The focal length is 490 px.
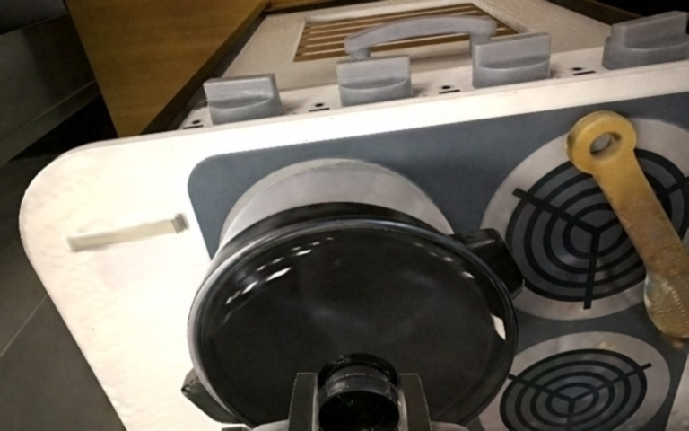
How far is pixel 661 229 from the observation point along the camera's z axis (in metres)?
0.234

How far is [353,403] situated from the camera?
165 millimetres

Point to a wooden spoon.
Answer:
(663, 237)

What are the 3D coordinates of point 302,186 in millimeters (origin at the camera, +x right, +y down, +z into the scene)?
(-17, -12, 203)

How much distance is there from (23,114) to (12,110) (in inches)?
0.89

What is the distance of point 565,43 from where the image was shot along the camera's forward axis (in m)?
0.333

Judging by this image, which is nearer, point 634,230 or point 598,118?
point 598,118

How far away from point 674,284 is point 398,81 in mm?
174

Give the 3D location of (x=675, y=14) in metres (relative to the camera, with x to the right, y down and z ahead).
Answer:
(0.167, -0.101, 0.250)

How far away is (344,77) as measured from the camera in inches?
10.31

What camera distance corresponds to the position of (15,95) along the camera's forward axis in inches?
27.36

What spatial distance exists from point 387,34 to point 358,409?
0.231 m

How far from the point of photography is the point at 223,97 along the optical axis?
264mm

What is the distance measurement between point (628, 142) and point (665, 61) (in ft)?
0.210

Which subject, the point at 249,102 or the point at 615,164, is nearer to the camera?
the point at 615,164

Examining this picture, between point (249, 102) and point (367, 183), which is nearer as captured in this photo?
point (367, 183)

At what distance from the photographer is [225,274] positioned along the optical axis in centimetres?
17.1

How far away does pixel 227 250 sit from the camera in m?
0.186
